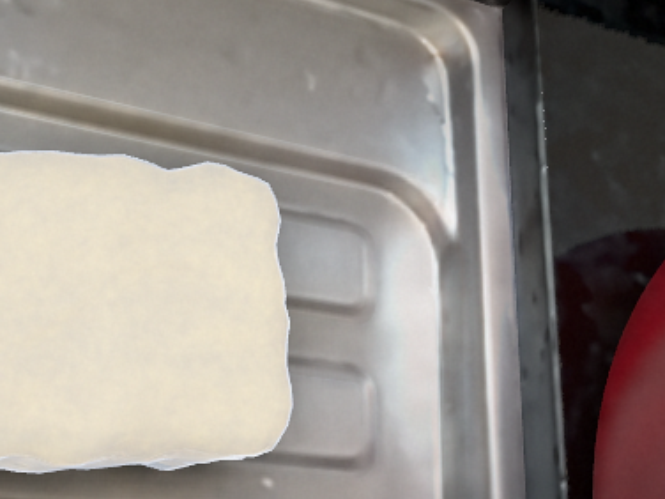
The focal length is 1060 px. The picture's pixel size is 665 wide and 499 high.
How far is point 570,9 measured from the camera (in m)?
0.349

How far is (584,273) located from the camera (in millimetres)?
314

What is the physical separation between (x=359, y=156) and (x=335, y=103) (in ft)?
0.059

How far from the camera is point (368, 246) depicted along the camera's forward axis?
31.6 centimetres

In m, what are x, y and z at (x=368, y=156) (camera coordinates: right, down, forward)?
(0.011, -0.028, 0.324)

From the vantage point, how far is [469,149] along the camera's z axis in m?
0.337

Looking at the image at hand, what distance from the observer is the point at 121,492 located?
26.2 cm

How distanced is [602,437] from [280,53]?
0.477 ft

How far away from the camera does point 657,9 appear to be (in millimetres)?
368

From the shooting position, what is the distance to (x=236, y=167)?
0.308 meters

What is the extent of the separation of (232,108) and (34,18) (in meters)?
0.059

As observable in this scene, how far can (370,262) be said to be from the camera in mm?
315

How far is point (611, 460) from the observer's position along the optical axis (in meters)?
0.269

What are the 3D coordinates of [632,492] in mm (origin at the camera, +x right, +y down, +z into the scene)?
(72, 59, 254)

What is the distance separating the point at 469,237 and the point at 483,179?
0.81 inches

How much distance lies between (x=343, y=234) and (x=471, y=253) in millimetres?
41

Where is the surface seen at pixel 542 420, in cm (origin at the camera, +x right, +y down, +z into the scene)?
(5.9, 4.8, 30.0)

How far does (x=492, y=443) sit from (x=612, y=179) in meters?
0.092
